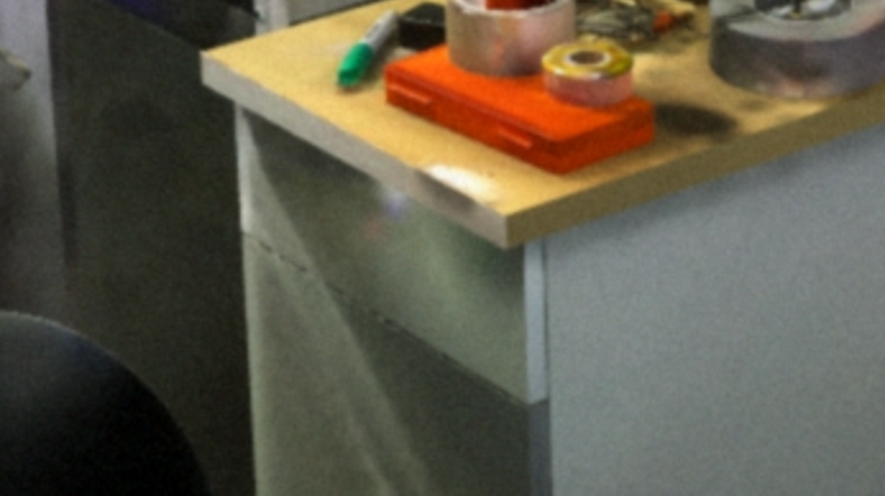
Width of the yellow tape roll seen at <587, 75> greater than 0.1 m?
=> no
